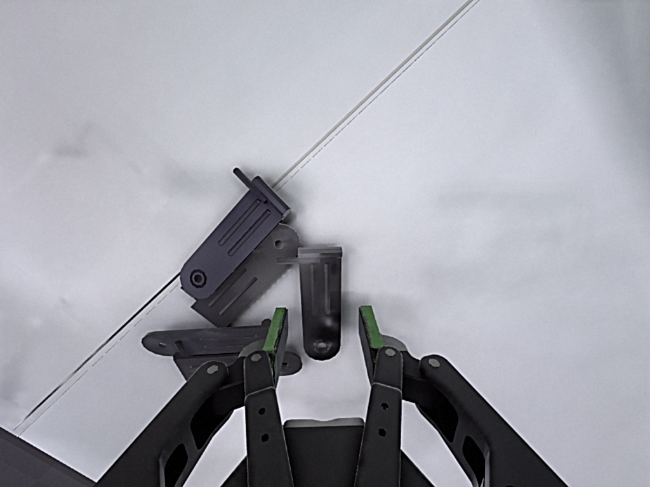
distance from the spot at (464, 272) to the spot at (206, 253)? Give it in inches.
About 7.5in.
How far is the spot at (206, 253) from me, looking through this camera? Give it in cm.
About 15.9cm.
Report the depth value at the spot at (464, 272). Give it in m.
About 0.172m.
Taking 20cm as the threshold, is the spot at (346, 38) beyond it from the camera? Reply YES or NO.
NO.
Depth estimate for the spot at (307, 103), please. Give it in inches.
About 5.5in.
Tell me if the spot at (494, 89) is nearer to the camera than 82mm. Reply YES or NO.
NO.
